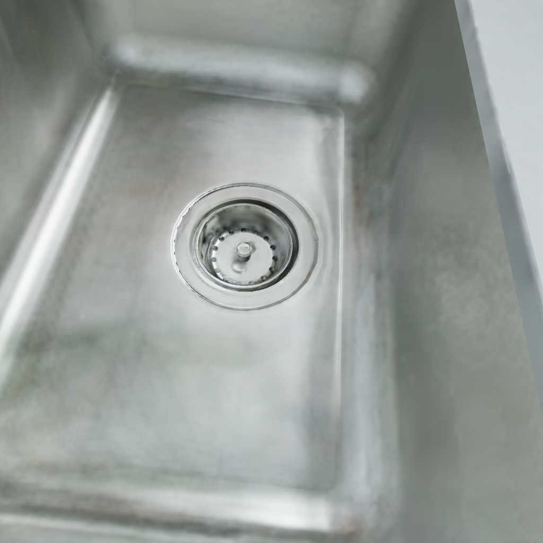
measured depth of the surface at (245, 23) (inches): 13.0
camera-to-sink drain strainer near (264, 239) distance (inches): 12.8
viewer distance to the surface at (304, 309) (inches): 10.6
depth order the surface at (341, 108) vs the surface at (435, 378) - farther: surface at (341, 108)
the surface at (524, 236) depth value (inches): 4.9
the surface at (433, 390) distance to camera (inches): 7.1
